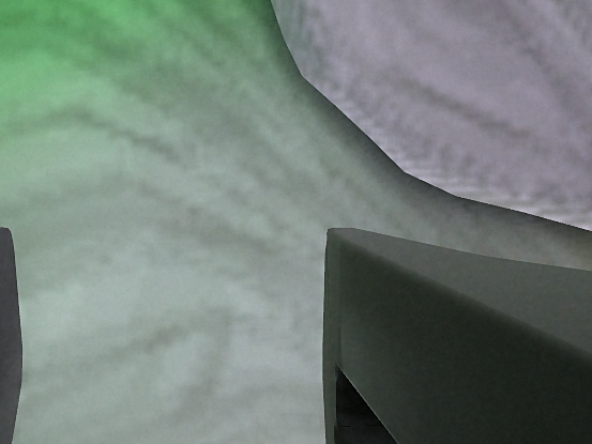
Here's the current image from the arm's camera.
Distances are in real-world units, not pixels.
Q1. How far are point (41, 186) and point (217, 274) from each other? Use a full sentence.
A1. From point (41, 186) to point (217, 274) it is 31 mm.

Q2. what is distance of point (415, 430) to the camera
Use a full sentence.
A2. In camera coordinates, point (415, 430) has a depth of 61 mm.

Q3. What's the depth to point (217, 274)? Use a full sentence.
A3. The distance between the lens and point (217, 274) is 195 mm.

Q4. Quick one: point (555, 41) nearer the lens than point (281, 223)? Answer yes or no.
A4. yes

Q5. Estimate depth: point (171, 225). Use a full sentence.
A5. Point (171, 225) appears at a camera distance of 194 mm.

Q6. How far is point (348, 164) from where the picture was taken? Use a full sentence.
A6. Relative to the camera, point (348, 164) sits at a depth of 200 mm.

